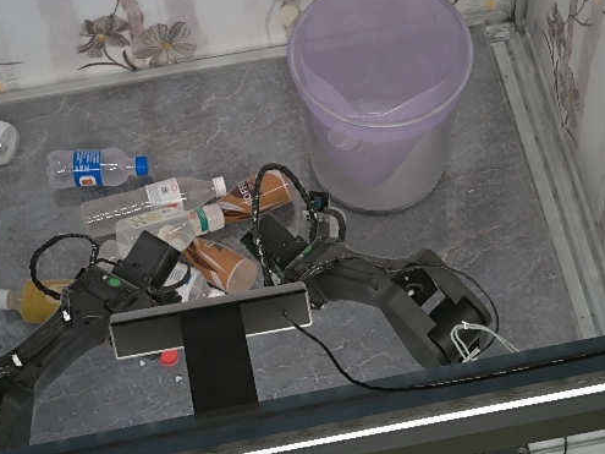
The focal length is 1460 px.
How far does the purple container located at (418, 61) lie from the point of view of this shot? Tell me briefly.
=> 222cm from the camera.
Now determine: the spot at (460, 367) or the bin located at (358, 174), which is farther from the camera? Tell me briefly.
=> The bin located at (358, 174) is farther.
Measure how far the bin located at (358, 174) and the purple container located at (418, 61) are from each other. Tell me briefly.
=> Straight line: 20cm.
